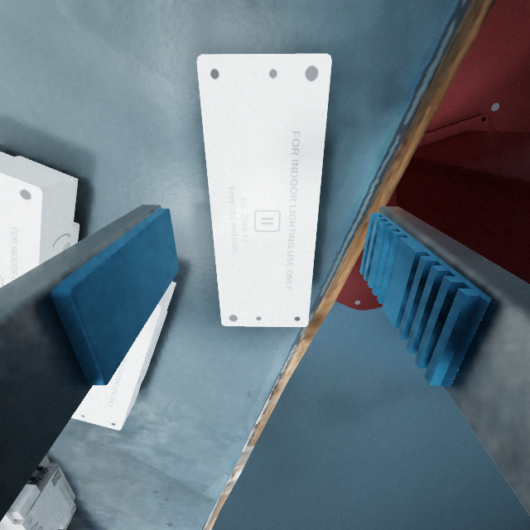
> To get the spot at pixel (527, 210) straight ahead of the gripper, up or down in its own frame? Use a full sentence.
In gripper coordinates, pointing straight at the spot at pixel (527, 210) requires the gripper to move down.
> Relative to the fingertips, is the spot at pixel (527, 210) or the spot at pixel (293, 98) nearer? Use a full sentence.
Between the spot at pixel (527, 210) and the spot at pixel (293, 98), my fingertips are closest to the spot at pixel (293, 98).
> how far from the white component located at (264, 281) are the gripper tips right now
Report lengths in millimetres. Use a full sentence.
The distance separating the white component located at (264, 281) from the fingertips is 24 millimeters.
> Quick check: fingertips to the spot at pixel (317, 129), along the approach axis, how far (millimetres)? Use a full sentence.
Projected onto the approach axis, the distance from the fingertips to the spot at pixel (317, 129) comes to 11 millimeters.
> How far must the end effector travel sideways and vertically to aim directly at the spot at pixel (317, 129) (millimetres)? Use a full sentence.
Lining the jaws up with the spot at pixel (317, 129) requires a translation of 14 millimeters to the right and 32 millimeters up.
